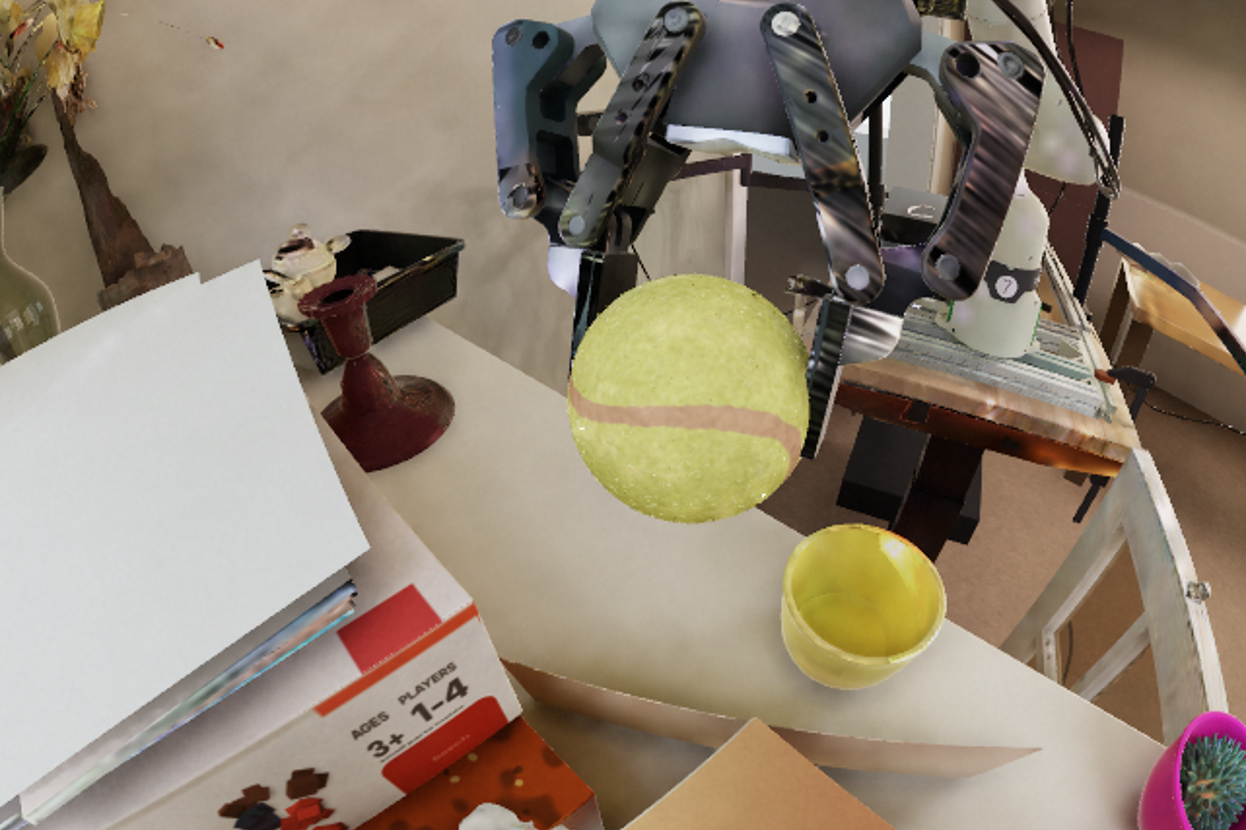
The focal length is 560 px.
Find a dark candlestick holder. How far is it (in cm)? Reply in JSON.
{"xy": [368, 416], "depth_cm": 29.6}
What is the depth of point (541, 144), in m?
0.150
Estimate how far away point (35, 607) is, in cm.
6.8
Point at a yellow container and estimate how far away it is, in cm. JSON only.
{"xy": [869, 584], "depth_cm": 19.2}
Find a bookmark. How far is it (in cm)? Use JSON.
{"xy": [541, 689], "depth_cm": 15.7}
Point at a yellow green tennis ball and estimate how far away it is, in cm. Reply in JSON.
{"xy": [692, 346], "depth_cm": 11.1}
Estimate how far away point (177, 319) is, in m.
0.180
